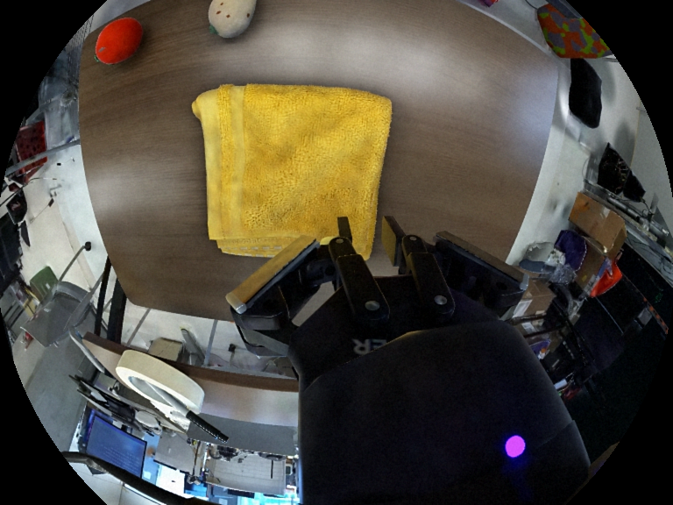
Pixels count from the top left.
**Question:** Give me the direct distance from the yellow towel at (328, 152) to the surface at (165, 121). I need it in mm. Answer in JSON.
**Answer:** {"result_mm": 181}

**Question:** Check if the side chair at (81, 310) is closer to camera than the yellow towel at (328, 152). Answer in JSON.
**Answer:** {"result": false}

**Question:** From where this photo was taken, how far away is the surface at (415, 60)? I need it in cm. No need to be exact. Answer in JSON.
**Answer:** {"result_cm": 16}

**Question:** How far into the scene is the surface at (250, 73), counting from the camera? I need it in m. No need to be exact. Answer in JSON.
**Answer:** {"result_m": 0.16}

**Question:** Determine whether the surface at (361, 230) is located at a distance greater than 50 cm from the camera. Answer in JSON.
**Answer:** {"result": false}

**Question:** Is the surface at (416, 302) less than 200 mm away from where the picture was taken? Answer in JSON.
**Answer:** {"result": true}

